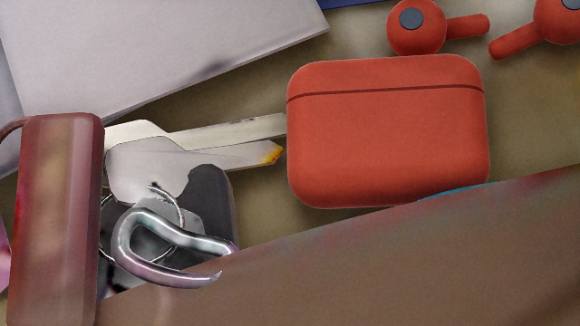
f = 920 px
Input: Camera distance of the surface at (381, 121)?
(A) 0.13m (B) 0.25m (C) 0.47m (D) 0.07m
Output: B
Input: How far apart are the surface at (366, 229) and the coral earbud case at (379, 126) in real space, point to point?
(A) 0.07m (B) 0.03m
Output: B
Input: Could you estimate how far the surface at (453, 164) is from the camera?
(A) 0.54m (B) 1.17m (C) 0.25m
Output: C
Input: Could you check if the coral earbud case at (379, 126) is closer to the camera than 0.33m?
(A) Yes (B) No
Output: A
Input: What depth would a depth sensor at the camera report for the surface at (92, 244)?
(A) 0.24m (B) 0.15m
Output: A
Input: Report the depth value at the surface at (366, 229).
(A) 0.48m (B) 0.23m
Output: B
